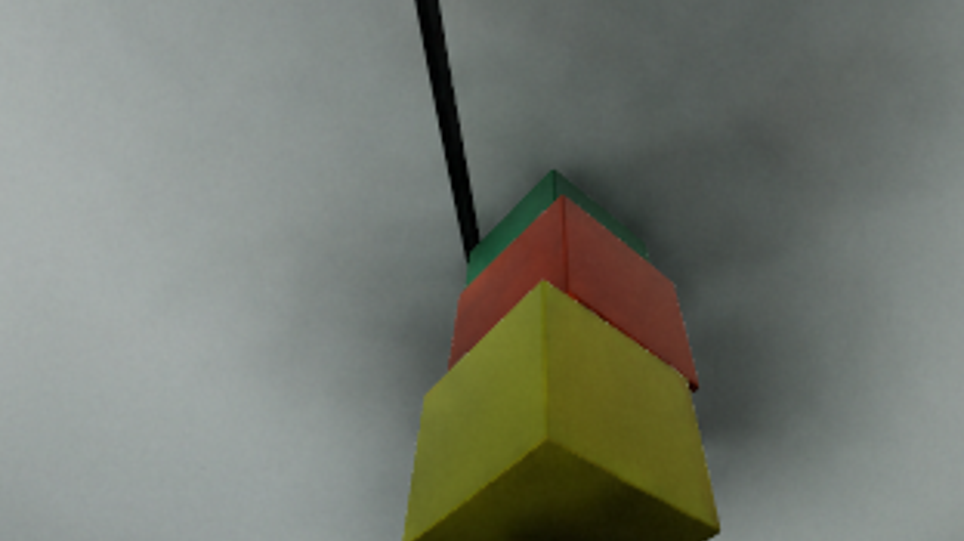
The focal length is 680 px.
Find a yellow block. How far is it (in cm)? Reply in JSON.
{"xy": [542, 418], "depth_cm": 12.2}
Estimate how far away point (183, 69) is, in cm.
21.4
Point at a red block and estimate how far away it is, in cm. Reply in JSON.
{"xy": [582, 245], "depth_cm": 18.2}
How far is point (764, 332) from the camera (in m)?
0.297
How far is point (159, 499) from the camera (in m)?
0.384
